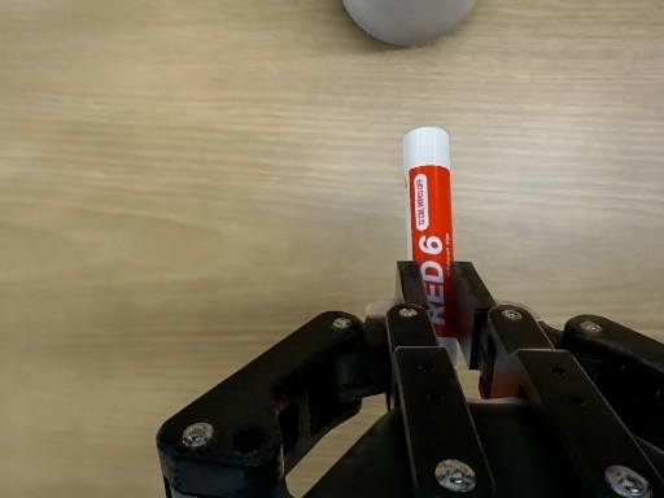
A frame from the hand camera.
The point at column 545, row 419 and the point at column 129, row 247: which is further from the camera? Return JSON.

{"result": "point at column 129, row 247"}

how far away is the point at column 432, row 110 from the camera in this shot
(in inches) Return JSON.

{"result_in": 11.1}

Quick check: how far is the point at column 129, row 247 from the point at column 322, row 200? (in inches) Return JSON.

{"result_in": 5.1}

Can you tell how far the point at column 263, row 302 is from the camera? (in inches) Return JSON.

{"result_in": 11.4}

